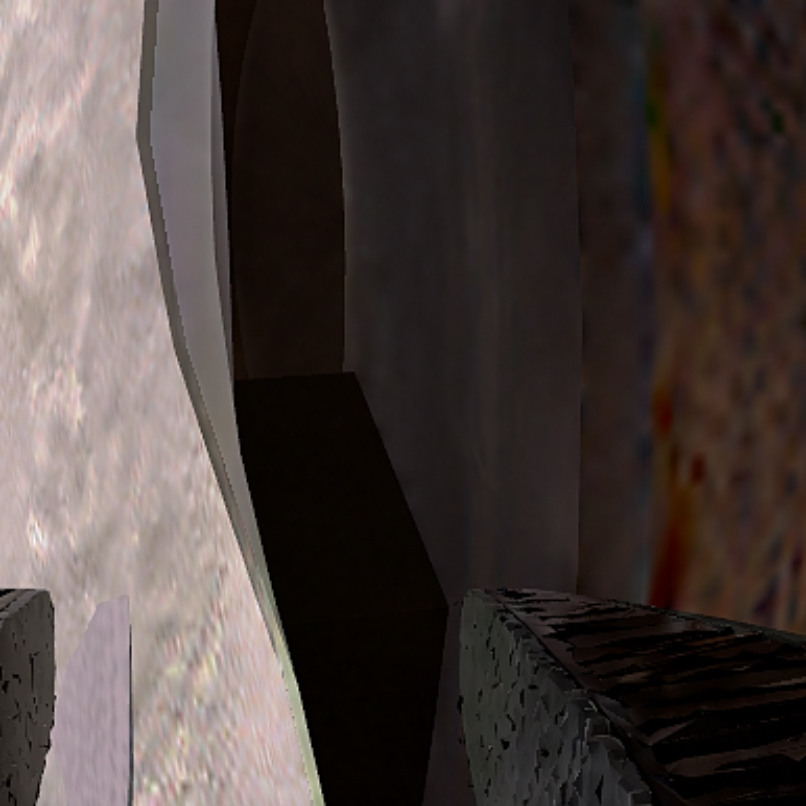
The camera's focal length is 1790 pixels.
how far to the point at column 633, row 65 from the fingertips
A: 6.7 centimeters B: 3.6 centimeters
A

